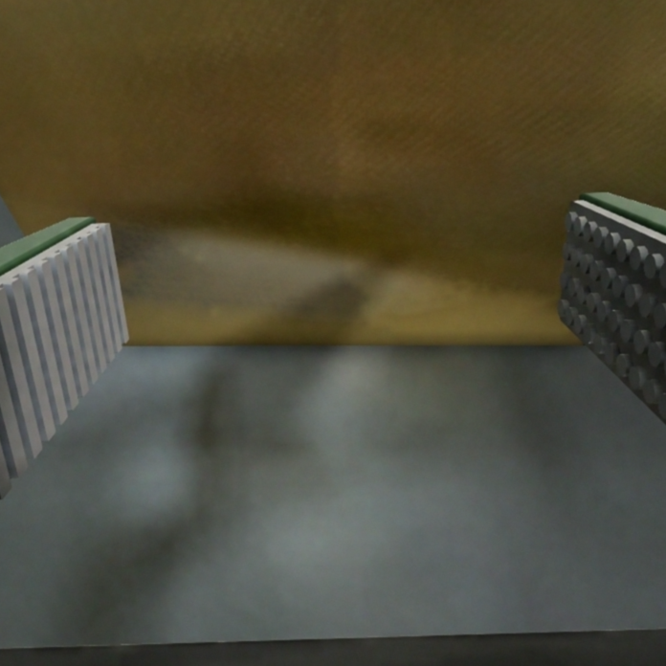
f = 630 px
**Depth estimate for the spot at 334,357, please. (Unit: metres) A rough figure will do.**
approx. 0.19 metres

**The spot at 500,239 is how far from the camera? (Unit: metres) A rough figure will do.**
approx. 0.15 metres

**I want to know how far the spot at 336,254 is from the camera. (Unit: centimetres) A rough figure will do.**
approx. 16 centimetres

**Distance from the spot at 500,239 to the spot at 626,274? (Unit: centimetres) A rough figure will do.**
approx. 7 centimetres

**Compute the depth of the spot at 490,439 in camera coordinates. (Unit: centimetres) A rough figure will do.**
approx. 17 centimetres

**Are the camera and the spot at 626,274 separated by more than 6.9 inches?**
no

